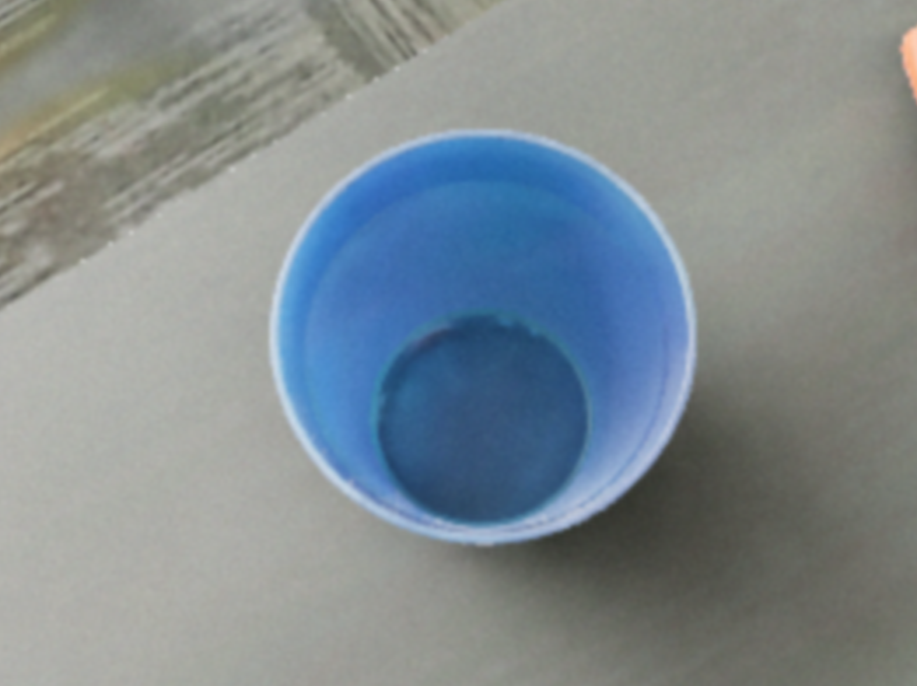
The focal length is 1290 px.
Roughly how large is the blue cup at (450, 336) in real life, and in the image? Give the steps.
Actual span ≈ 7.5 cm
Edge pixels: (270, 336), (696, 336)
Span in the image = 696 − 270 = 426 px
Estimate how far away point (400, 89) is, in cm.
32.0
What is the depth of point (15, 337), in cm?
30.0
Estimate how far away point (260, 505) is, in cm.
29.7
